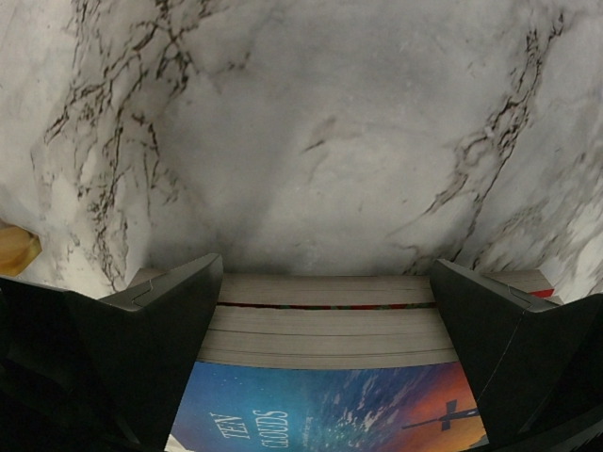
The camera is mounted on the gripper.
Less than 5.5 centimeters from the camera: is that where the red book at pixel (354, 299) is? No.
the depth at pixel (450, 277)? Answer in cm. ~9.4 centimeters.
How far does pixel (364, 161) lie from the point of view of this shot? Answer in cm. ~9.6 centimeters.
